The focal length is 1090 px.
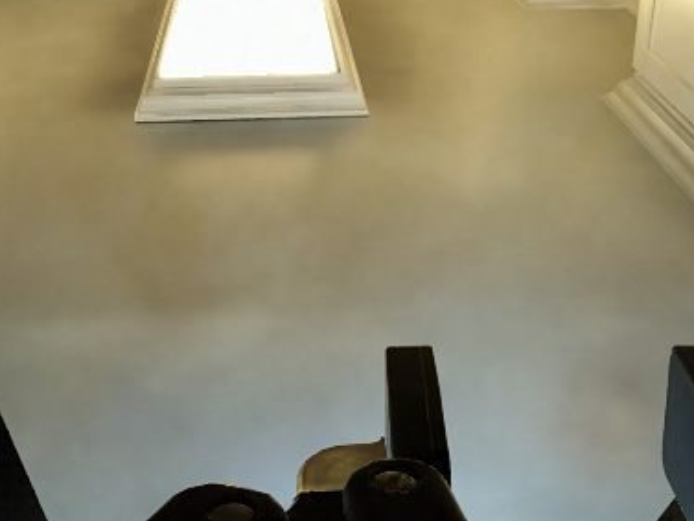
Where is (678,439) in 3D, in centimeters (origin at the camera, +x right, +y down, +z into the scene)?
(4.9, 2.6, 16.1)

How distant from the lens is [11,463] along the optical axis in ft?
2.772

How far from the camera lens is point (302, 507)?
0.422ft

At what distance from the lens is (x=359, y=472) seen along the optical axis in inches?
4.88

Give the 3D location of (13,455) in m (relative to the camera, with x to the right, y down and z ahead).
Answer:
(-0.259, 0.151, 0.851)

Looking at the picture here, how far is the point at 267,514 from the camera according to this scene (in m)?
0.117

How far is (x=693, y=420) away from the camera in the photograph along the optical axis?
15.3cm

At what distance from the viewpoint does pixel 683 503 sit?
159 millimetres

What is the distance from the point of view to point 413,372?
15.5 centimetres

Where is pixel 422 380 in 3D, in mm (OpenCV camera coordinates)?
(11, 17, 153)

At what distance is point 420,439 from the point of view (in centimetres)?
13.7

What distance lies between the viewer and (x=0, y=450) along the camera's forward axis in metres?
0.859
